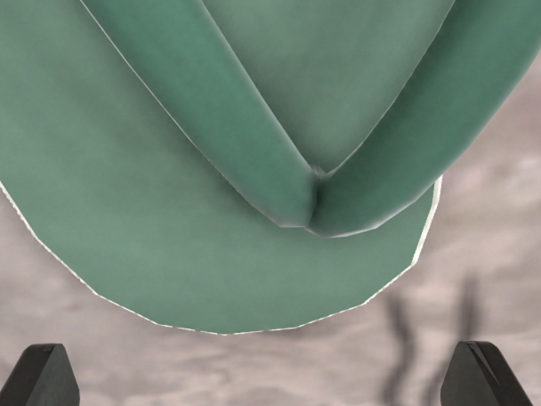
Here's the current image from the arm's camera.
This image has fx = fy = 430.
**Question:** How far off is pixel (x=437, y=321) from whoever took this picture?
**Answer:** About 134mm

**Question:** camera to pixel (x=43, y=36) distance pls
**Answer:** About 65mm

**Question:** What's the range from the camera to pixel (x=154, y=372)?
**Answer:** About 142mm

